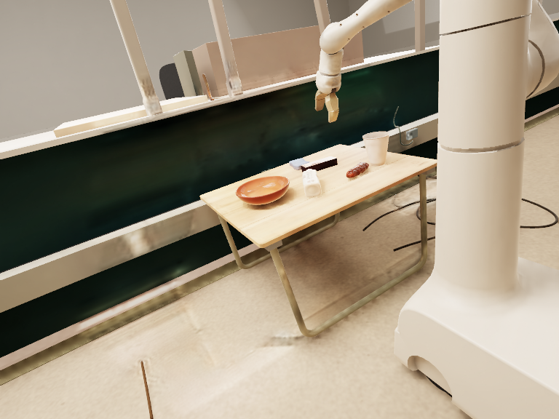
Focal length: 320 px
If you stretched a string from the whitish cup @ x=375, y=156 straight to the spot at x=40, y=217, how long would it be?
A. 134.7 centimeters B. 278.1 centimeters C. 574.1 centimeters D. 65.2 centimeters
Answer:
A
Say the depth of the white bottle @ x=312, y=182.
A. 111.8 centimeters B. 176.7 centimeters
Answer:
A
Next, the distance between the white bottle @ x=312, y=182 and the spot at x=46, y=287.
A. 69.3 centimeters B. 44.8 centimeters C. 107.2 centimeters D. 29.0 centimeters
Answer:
C
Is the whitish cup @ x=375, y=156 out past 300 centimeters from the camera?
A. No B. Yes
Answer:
A
